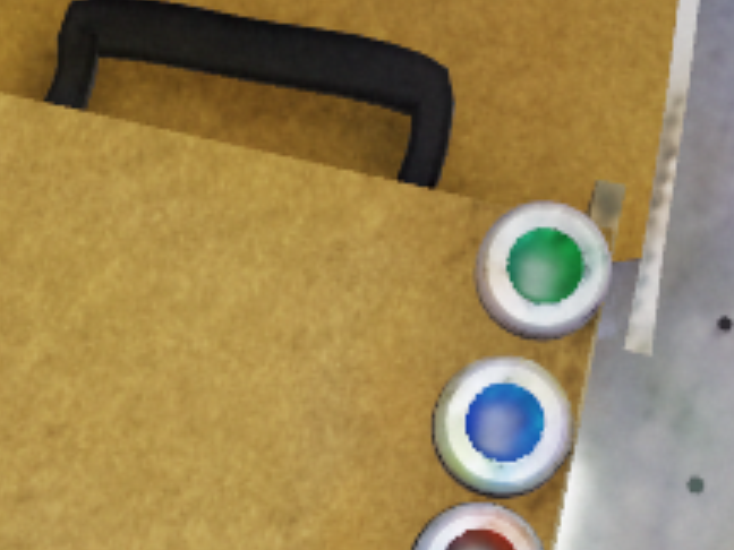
The blue button at (x=453, y=398) is at a depth of 2.34 m.
Point (x=49, y=405) is at a depth of 2.37 m.
Point (x=711, y=269) is at a depth of 2.82 m.
The black handle at (x=239, y=45) is at a depth of 2.47 m.
The green button at (x=514, y=222) is at a depth of 2.35 m.
Point (x=39, y=300) is at a depth of 2.38 m.
Point (x=107, y=368) has a depth from the camera of 2.38 m.
In camera coordinates, point (x=225, y=314) has a depth of 2.38 m.
